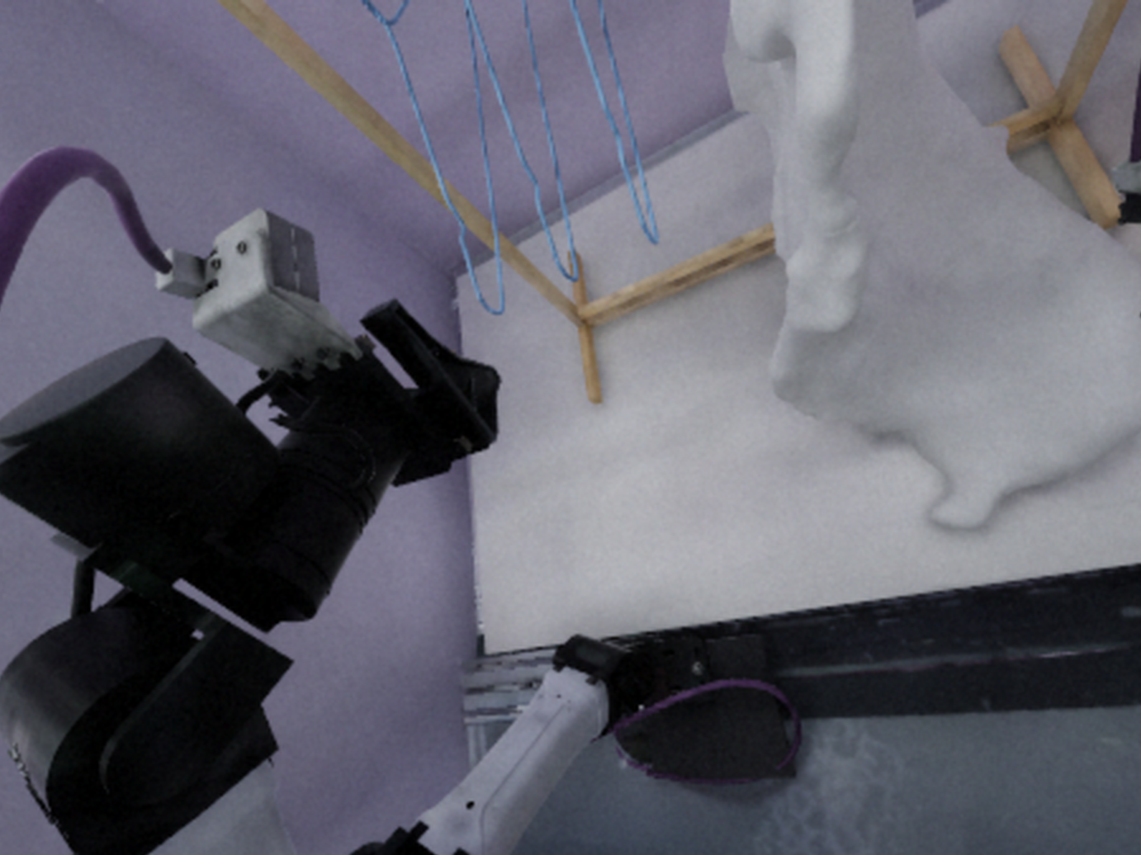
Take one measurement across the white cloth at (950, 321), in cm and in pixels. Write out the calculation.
Physical span ≈ 51.5 cm
Endpoints: (722, 60), (1079, 468)
Span in pixels = √((1079 - 722)² + (468 - 60)²) = 542 px
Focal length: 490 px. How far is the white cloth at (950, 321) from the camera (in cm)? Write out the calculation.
Distance = focal length · physical span / span in pixels = 490 · 51.5 / 542 = 46.6 cm
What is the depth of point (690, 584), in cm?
63.3
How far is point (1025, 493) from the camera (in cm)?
49.4
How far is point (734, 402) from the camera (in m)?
0.66
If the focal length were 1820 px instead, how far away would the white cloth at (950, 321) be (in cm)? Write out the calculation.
Distance = focal length · physical span / span in pixels = 1820 · 51.5 / 542 = 172.9 cm
